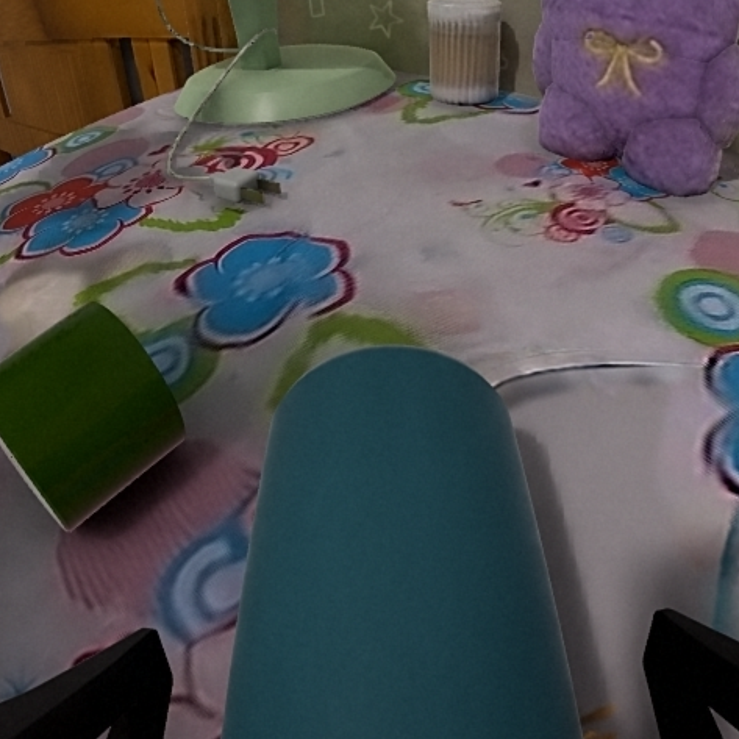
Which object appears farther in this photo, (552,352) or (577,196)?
(577,196)

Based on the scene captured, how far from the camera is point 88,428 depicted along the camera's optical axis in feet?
0.473

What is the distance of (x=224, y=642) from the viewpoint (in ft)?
0.456

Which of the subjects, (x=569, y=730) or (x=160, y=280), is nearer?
(x=569, y=730)

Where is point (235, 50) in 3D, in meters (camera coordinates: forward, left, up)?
(0.474, 0.120, 0.278)

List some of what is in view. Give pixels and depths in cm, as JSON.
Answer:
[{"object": "green cup", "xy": [52, 410], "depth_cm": 13.9}, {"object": "power plug", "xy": [241, 185], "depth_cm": 30.7}]

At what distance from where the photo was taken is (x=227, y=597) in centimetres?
14.9

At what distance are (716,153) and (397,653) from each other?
327 millimetres

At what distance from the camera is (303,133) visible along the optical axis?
1.281ft

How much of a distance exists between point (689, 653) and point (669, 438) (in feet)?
0.362

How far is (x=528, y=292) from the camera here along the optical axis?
239 millimetres

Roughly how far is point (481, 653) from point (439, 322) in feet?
0.529

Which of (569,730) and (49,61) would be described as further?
(49,61)

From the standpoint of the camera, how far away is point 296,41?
0.559m

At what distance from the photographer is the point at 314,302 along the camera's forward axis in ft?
0.795

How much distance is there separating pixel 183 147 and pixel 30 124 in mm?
960

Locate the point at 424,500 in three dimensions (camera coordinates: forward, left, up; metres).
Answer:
(0.097, -0.009, -0.021)

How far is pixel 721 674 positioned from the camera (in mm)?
70
